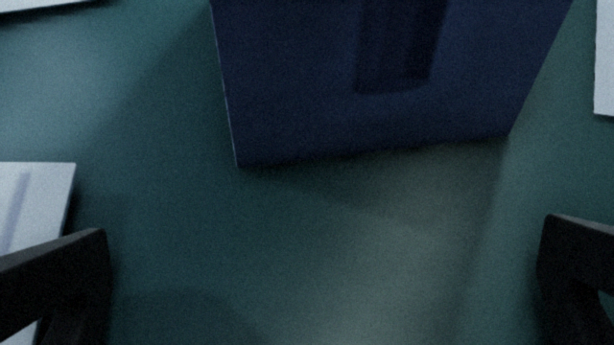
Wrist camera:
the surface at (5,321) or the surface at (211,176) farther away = the surface at (211,176)
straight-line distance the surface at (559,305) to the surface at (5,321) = 9.4 cm
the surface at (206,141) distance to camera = 15.3 cm
